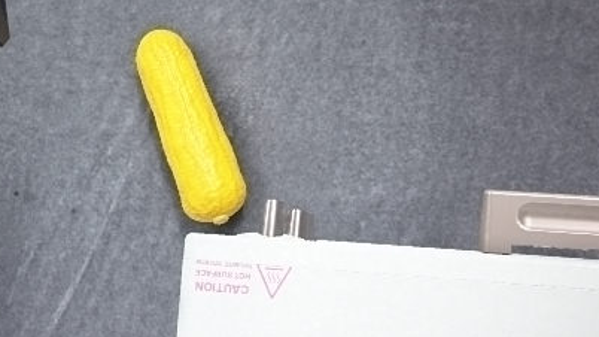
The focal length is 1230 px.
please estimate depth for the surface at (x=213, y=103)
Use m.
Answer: Looks like 0.815 m.
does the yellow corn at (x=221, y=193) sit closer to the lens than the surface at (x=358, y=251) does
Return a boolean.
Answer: False
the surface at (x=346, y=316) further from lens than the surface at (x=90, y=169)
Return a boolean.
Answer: False
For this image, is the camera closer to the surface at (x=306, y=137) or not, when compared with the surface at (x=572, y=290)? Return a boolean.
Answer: False
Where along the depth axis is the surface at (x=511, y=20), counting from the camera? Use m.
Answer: 0.782 m from the camera.
